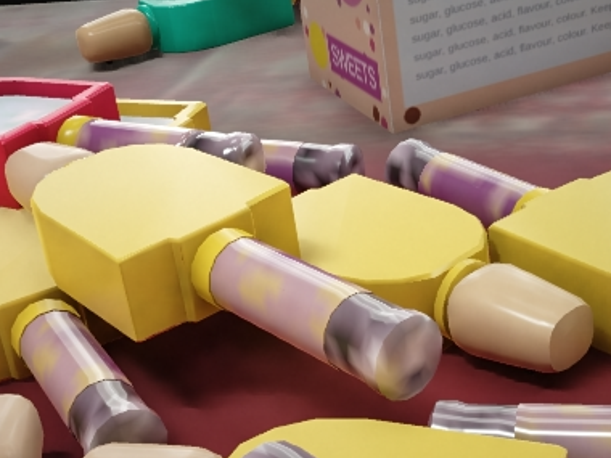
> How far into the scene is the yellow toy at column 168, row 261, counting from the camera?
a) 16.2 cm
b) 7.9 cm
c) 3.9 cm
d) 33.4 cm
d
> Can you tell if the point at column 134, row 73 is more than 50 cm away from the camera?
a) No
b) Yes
b
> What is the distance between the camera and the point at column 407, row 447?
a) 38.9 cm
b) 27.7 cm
b
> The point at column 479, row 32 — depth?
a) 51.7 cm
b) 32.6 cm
a
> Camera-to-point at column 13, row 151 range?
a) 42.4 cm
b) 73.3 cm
a
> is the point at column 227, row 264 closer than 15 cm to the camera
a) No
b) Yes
a
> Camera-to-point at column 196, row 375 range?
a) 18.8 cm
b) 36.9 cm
b
